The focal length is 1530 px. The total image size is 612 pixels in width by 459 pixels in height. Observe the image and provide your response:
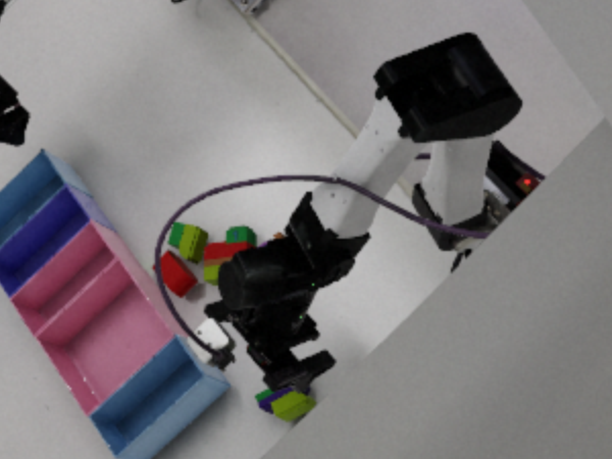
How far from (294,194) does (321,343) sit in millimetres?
214

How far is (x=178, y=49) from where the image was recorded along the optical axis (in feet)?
7.336

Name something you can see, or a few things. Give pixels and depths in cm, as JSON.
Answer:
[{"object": "small pink container", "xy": [64, 270], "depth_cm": 217.0}, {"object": "large pink container", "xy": [98, 327], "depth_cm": 215.4}, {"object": "light blue container", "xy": [41, 180], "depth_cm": 224.4}, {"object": "red toy brick", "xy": [170, 266], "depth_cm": 208.8}, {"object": "dark blue container", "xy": [64, 213], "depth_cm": 220.3}]

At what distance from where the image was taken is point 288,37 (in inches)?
85.20

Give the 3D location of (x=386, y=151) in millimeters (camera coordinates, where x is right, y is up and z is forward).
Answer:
(83, 80, 1595)

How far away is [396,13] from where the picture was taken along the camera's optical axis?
6.903ft

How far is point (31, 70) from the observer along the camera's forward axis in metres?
2.339

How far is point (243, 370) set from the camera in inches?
80.60

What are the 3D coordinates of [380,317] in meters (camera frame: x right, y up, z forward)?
(0.095, -0.113, 1.989)

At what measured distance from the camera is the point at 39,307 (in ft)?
7.220

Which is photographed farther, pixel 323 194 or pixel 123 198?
pixel 123 198

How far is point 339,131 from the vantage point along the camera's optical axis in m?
2.089

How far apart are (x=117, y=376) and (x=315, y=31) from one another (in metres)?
0.554

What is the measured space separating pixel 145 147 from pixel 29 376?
0.369 metres

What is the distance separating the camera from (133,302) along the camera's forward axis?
84.32 inches

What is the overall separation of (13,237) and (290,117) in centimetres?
43.4

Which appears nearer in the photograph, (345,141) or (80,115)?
(345,141)

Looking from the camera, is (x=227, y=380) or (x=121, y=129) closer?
(x=227, y=380)
